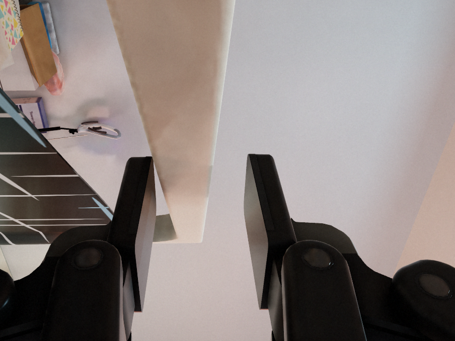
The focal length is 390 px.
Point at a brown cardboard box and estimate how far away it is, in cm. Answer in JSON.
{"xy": [34, 39], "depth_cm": 144.7}
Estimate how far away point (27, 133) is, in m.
0.09
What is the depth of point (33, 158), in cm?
10.2
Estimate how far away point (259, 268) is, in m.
0.09
